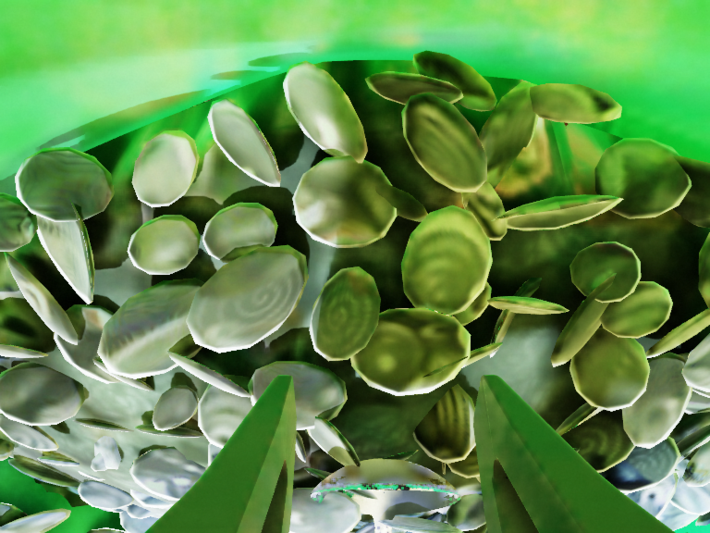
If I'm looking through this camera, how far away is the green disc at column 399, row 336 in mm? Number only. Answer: 113
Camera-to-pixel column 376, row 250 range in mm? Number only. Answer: 117
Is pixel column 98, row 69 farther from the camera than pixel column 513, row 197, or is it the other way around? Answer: pixel column 513, row 197
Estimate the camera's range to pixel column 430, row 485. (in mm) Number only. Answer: 113
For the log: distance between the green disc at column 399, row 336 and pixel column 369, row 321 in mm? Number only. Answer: 8
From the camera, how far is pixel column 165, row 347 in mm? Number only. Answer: 117
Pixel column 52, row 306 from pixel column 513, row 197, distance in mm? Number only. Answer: 106
